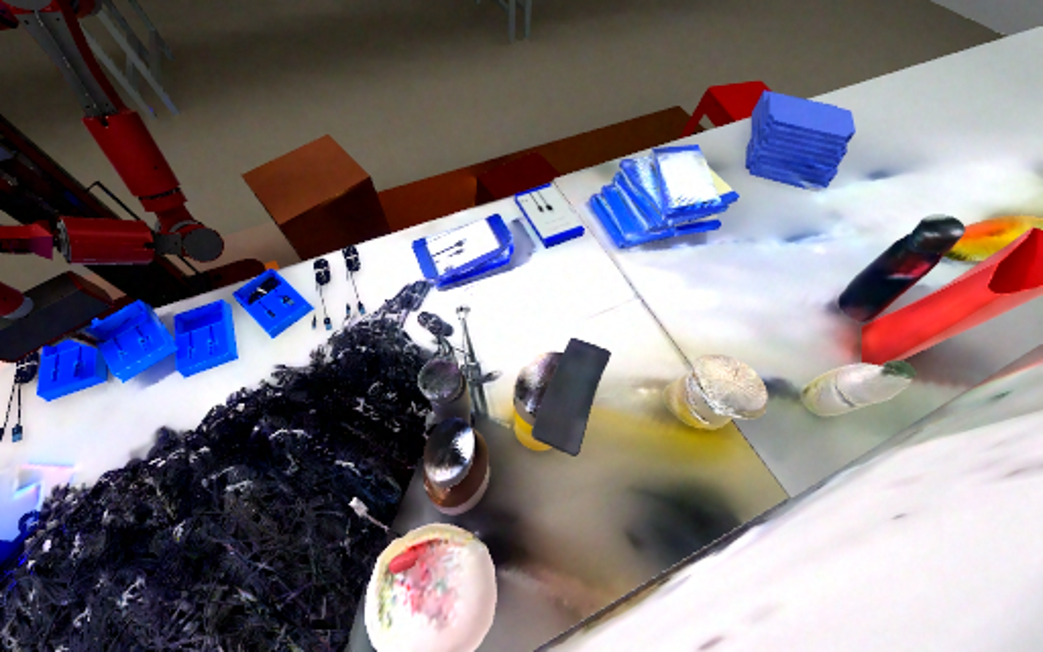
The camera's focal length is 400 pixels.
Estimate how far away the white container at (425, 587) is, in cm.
50.3
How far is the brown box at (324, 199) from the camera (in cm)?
126.1
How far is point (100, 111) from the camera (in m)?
0.618
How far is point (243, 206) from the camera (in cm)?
206.7
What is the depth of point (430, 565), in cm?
47.9
